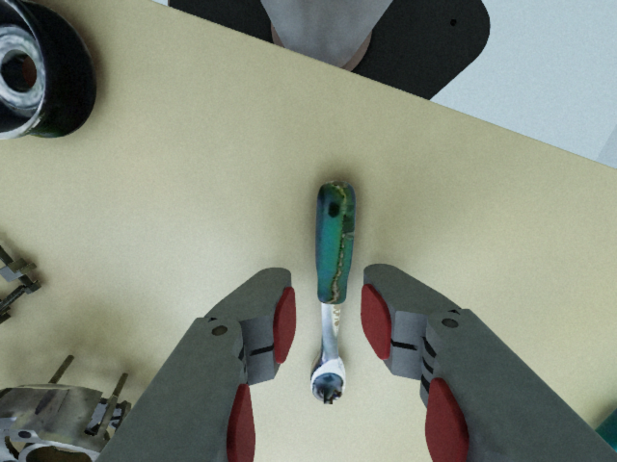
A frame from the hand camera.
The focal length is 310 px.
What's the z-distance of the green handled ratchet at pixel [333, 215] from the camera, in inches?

Approx. 6.3 in.

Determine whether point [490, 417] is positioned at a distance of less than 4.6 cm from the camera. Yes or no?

No.

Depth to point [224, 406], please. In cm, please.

Approx. 8.7 cm.

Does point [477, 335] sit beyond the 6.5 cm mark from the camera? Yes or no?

Yes.

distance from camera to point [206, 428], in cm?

Approx. 8.0 cm.

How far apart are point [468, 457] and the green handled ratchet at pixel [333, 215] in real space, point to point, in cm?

Approx. 10.8 cm.

